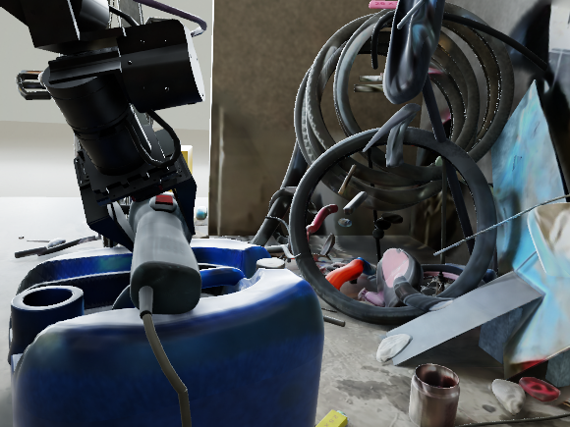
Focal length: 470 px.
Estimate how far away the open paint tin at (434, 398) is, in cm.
94.0
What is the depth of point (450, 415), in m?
0.951
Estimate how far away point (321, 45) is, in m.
2.169
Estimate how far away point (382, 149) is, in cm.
234.6
